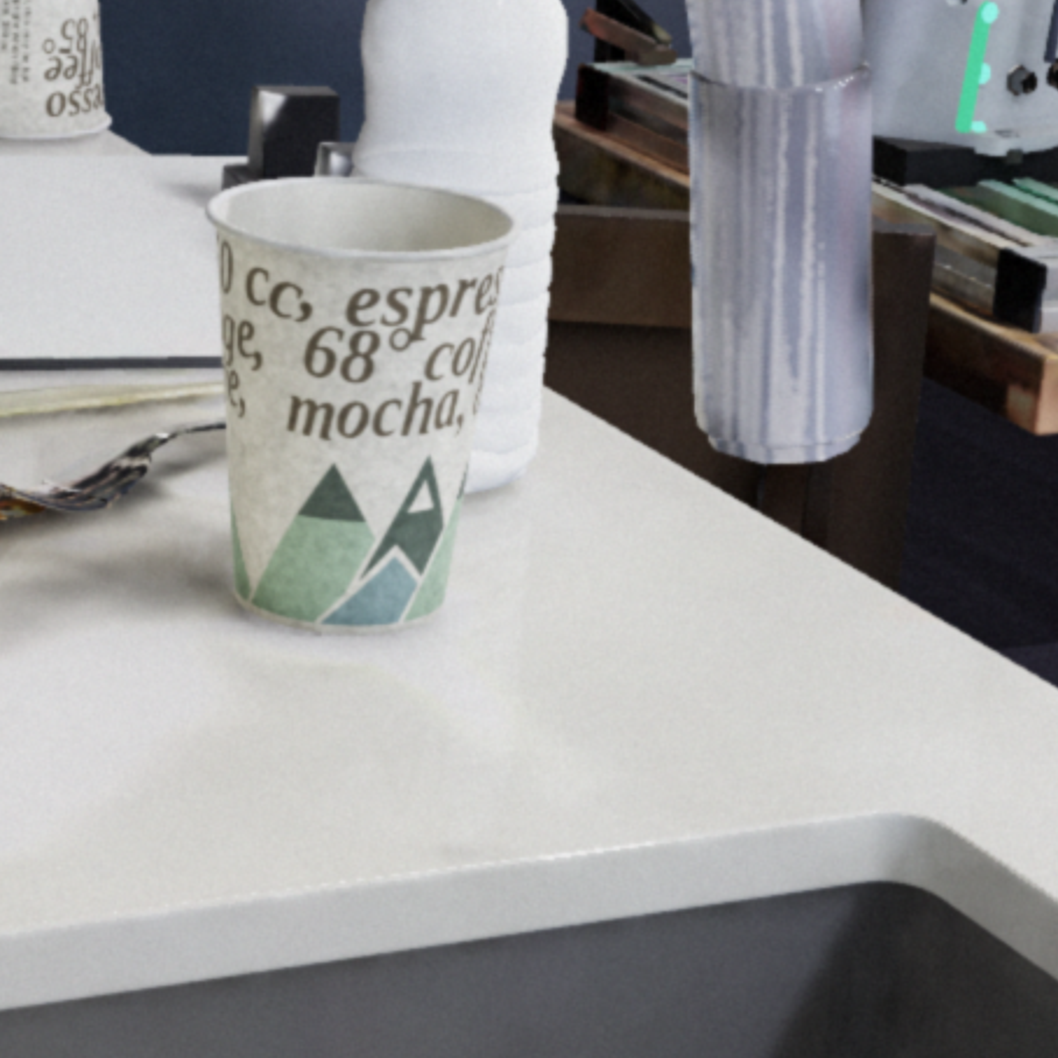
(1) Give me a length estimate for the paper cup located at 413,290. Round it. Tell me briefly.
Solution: I'd say 14 centimeters.
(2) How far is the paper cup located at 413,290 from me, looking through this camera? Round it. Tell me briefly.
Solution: The paper cup located at 413,290 sits about 93 centimeters away.
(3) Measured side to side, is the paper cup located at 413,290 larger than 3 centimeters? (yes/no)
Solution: Yes
